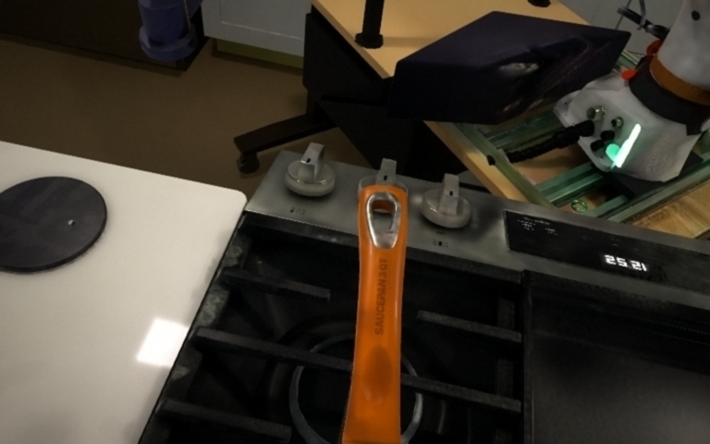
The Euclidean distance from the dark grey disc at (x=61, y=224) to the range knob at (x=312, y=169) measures 23 cm.
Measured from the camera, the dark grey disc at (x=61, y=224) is 51 cm away.
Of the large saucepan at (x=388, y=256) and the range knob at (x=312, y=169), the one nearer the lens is the large saucepan.
